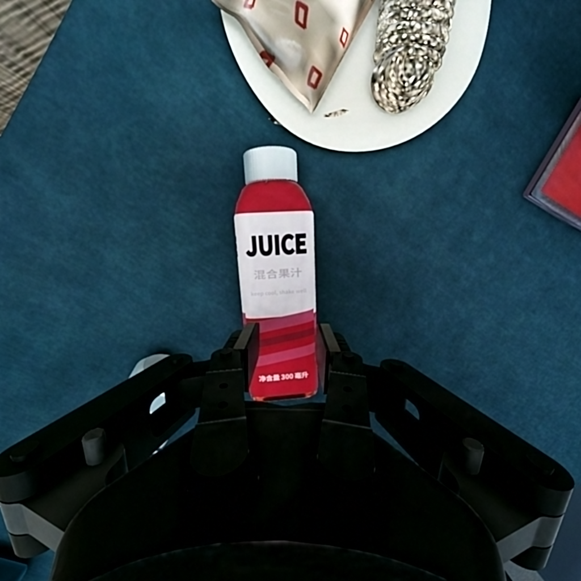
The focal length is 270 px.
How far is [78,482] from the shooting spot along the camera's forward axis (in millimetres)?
64

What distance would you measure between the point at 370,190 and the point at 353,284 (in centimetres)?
8.6

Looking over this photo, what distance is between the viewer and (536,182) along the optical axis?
243mm

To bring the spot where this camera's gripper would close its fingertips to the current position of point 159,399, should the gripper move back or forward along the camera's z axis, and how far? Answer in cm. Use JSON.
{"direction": "forward", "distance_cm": 5.2}

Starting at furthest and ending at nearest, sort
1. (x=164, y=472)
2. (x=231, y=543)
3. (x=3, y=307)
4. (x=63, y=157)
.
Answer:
(x=3, y=307) → (x=63, y=157) → (x=164, y=472) → (x=231, y=543)

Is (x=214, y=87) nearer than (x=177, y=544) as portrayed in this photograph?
No

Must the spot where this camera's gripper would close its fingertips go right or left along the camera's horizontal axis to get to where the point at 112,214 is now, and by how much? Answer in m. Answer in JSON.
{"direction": "left", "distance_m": 0.148}

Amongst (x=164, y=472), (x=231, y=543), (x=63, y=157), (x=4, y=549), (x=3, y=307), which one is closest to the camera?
(x=231, y=543)

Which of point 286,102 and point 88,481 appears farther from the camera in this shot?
point 286,102

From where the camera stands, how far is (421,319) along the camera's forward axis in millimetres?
271

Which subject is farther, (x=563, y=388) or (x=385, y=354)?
(x=563, y=388)

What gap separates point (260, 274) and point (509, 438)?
0.495 feet

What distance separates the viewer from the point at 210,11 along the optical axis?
20.1 centimetres

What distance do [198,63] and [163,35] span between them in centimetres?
3.0

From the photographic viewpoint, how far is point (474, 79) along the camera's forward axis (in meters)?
0.228

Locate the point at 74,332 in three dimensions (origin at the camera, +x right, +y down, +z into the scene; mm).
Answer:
(-196, 38, 243)

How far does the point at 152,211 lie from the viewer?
22.7 cm

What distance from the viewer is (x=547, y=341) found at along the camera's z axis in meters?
0.291

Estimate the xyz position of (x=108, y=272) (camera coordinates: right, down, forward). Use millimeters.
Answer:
(-160, -16, 234)

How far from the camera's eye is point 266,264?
18.8 centimetres

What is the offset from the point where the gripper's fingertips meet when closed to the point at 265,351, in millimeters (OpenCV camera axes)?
(-17, 16, 50)

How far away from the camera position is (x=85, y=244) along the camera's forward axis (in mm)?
228

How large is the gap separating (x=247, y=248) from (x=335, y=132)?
0.403 feet

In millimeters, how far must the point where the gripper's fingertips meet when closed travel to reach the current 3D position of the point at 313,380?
77

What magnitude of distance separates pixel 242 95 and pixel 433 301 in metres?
0.253

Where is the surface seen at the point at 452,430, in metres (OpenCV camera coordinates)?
(0.047, 0.040, 0.077)

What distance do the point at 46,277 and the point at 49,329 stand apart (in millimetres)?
48
